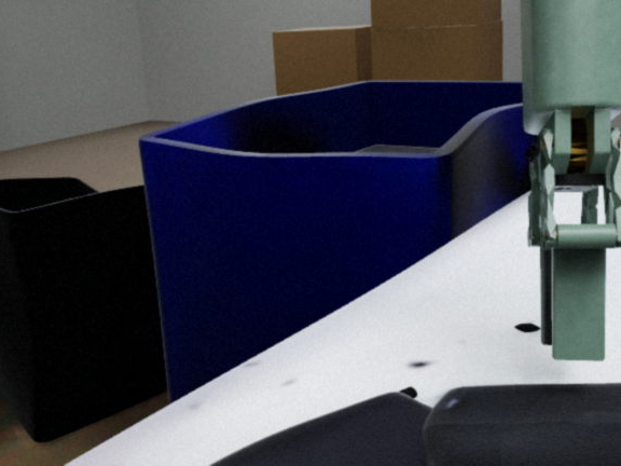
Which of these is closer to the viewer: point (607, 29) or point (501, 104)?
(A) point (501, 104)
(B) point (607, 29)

(B) point (607, 29)

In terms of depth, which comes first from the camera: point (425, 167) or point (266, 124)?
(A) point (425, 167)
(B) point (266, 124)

(A) point (425, 167)

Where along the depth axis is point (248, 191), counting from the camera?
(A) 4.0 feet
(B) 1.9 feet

(A) 4.0 feet

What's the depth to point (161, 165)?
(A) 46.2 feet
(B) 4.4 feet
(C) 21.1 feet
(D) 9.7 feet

(B) 4.4 feet

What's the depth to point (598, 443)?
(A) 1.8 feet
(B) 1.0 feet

(B) 1.0 feet

